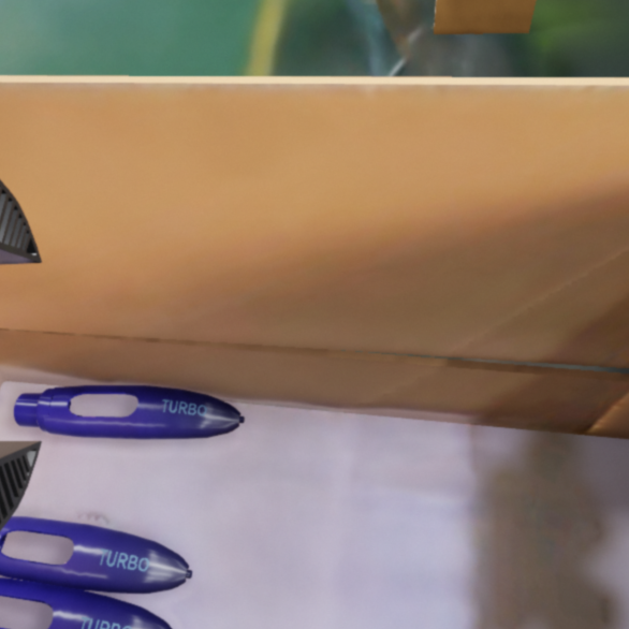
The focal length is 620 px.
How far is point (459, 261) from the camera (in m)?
0.288
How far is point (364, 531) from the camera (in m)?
0.392
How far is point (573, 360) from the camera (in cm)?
34.3
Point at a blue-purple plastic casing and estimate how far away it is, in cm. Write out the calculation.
Pixel: (202, 417)
Edges: (13, 412), (240, 412)
Size in the image = 240 − 13 = 227 px
Real size ≈ 16.0 cm
Distance from the camera = focal length × real size / size in the image = 620 × 16.0 / 227 = 43.7 cm
